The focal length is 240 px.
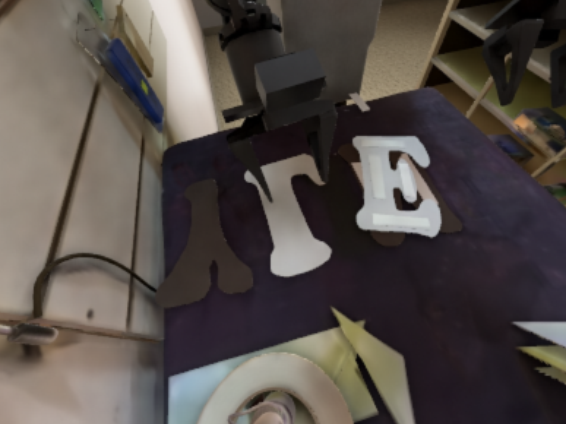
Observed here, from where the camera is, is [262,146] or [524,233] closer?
[524,233]

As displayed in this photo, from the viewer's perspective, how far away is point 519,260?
28.5 cm

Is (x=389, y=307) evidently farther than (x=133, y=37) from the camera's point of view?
No

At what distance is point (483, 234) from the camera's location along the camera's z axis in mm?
306

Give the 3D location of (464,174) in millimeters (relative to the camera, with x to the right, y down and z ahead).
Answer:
(278, -58, 358)

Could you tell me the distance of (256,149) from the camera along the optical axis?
0.424 meters

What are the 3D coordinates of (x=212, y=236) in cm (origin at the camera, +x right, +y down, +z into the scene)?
(-9.5, 3.2, 34.1)

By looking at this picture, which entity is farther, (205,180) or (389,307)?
(205,180)

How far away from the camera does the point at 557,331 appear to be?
221 millimetres

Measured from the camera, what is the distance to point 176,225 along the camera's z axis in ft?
1.174

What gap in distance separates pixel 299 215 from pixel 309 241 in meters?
0.043

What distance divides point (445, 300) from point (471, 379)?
0.074 m

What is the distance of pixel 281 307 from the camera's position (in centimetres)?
28.6

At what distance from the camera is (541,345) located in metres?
0.240

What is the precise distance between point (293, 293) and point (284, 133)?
28.0cm

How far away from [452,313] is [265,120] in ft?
0.944

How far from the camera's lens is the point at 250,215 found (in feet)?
1.165

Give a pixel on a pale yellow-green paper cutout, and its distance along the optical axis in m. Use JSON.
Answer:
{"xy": [379, 357], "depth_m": 0.247}
